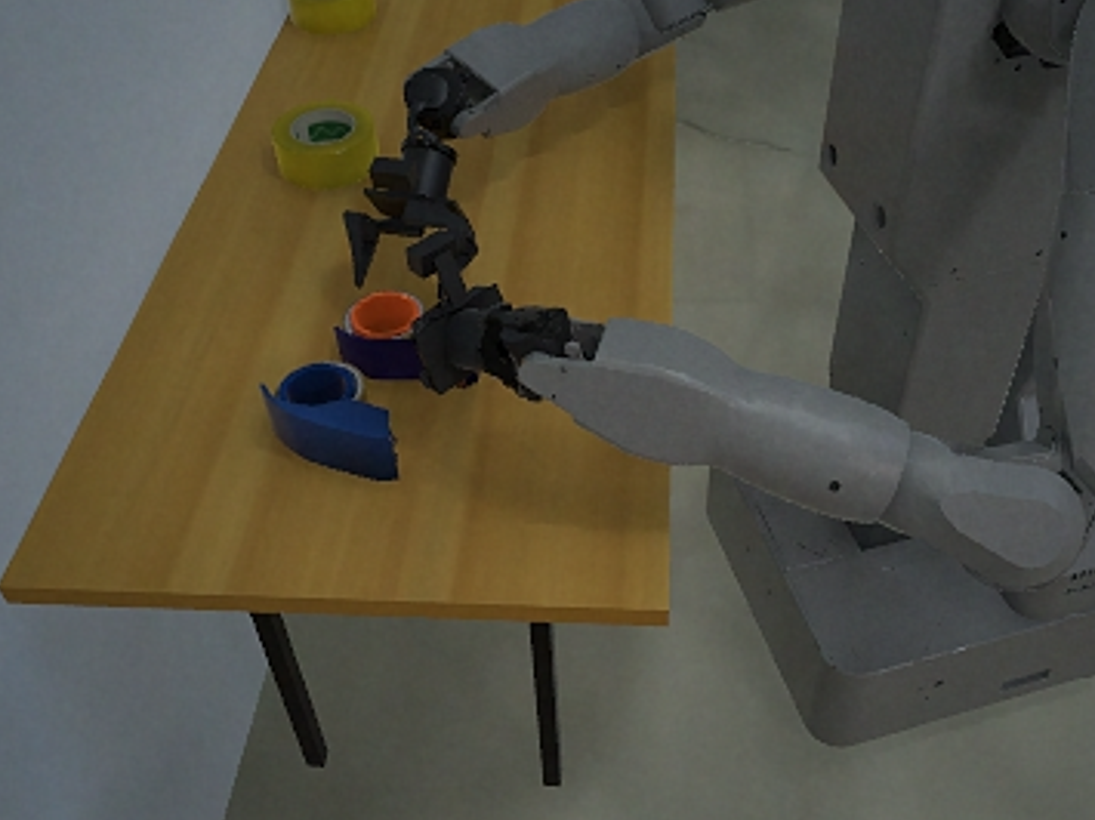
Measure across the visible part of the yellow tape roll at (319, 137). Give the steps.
Real size ≈ 12.6 cm
Edge pixels: (275, 153), (375, 136)
Size in pixels = √((375 − 275)² + (153 − 136)²) = 101 px
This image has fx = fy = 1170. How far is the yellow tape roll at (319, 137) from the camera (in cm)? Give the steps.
Depth = focal length × real size / size in pixels = 1170 × 12.6 / 101 = 146.0 cm
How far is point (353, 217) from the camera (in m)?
1.25
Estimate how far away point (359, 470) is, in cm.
113.4
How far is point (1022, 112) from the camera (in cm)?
114.9
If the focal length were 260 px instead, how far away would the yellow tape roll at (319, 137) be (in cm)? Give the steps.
Depth = focal length × real size / size in pixels = 260 × 12.6 / 101 = 32.4 cm
